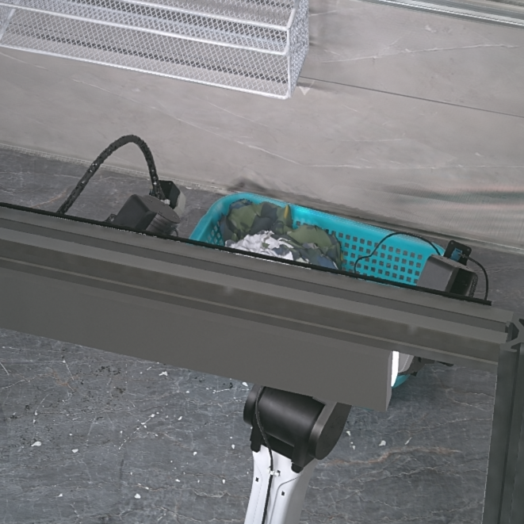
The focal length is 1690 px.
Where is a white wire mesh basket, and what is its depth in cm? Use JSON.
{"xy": [97, 21], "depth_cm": 222.4}
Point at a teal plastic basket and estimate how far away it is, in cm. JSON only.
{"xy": [374, 231], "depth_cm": 233.1}
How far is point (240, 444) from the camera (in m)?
2.221
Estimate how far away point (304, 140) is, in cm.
245.8
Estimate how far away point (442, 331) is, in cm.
106.0
